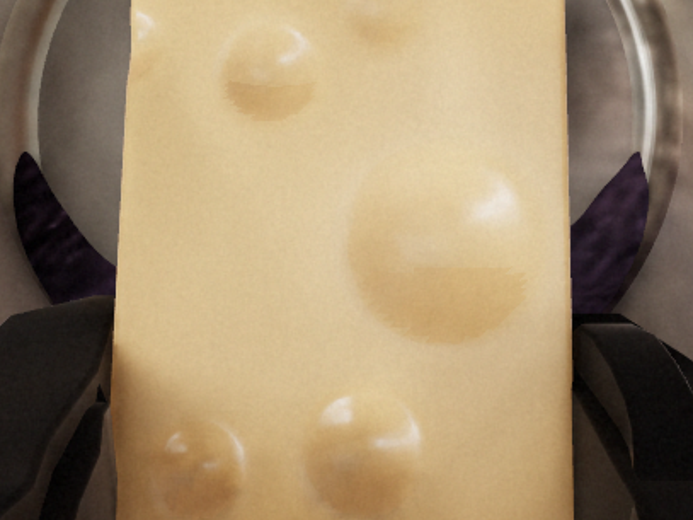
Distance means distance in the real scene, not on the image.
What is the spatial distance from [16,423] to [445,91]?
0.044 meters

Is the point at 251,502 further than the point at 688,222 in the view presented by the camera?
No

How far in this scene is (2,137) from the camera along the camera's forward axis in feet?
0.411

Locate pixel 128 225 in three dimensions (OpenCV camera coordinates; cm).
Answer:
(-1.8, -0.3, 7.9)

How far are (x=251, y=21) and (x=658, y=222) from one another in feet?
0.242

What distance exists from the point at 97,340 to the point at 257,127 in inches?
0.88

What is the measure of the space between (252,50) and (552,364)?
37 millimetres

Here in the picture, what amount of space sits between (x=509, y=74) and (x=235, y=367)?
1.35 inches

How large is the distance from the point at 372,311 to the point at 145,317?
0.061ft

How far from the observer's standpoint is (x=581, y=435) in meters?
0.076

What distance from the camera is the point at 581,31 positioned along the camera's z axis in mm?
124

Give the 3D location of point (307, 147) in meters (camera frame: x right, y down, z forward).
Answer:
(-0.003, -0.010, 0.081)

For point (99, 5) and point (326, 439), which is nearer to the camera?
point (326, 439)

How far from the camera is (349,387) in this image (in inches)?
3.07

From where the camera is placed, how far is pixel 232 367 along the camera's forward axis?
0.077 meters

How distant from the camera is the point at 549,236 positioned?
8.1cm

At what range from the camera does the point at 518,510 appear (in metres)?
0.077

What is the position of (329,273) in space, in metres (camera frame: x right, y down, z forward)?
(-0.001, 0.001, 0.079)

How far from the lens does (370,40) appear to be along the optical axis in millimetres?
83

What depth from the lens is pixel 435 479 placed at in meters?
0.077

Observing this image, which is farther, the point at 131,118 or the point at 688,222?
the point at 688,222
